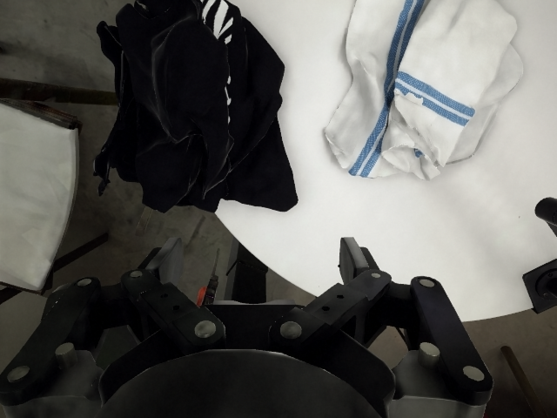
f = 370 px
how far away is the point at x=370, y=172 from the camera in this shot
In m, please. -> 0.495
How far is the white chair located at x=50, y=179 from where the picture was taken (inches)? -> 32.1
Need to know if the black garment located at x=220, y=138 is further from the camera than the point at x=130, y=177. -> No.
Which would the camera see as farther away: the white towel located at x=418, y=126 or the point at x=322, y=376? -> white towel located at x=418, y=126
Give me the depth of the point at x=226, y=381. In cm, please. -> 6.6
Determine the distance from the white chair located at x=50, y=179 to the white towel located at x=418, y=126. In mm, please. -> 772
